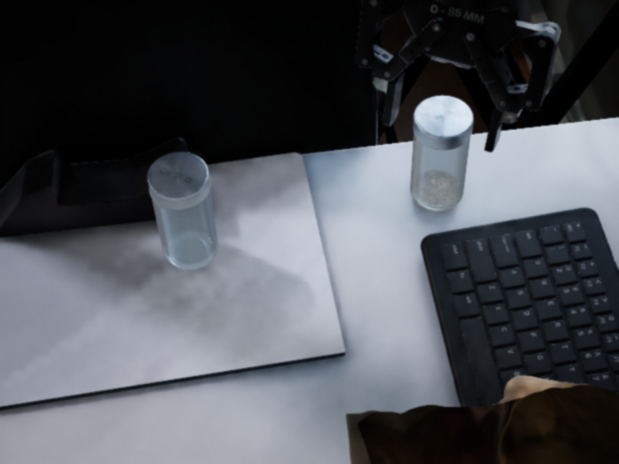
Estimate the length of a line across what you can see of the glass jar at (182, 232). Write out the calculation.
Actual span ≈ 4.2 cm
Opposite edges: (159, 236), (215, 228)
Span in the image = sqrt((215 - 159)^2 + (236 - 228)^2) = 57 px
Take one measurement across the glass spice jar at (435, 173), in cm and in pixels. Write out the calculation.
Actual span ≈ 4.2 cm
Opposite edges: (411, 172), (465, 175)
Span in the image = sqrt((465 - 411)^2 + (175 - 172)^2) = 54 px
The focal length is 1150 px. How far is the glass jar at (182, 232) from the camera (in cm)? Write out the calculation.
Depth = focal length * actual span / span in the image = 1150 * 4.2 / 57 = 84.7 cm
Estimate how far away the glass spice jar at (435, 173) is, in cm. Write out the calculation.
Depth = focal length * actual span / span in the image = 1150 * 4.2 / 54 = 89.4 cm
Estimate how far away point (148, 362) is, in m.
0.832
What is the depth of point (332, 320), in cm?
85.1
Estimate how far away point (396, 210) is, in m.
0.921
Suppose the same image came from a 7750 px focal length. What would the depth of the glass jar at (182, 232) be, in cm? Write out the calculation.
Depth = focal length * actual span / span in the image = 7750 * 4.2 / 57 = 571.1 cm
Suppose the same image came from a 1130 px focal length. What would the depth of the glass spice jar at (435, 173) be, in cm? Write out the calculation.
Depth = focal length * actual span / span in the image = 1130 * 4.2 / 54 = 87.9 cm
